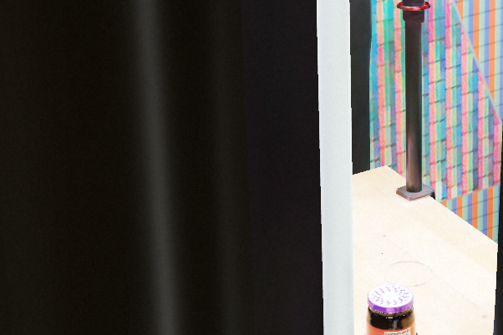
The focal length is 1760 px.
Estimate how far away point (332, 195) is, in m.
1.565
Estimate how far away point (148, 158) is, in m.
1.386
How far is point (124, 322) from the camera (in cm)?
140.8
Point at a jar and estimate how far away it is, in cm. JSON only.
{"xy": [403, 331], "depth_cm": 248.5}
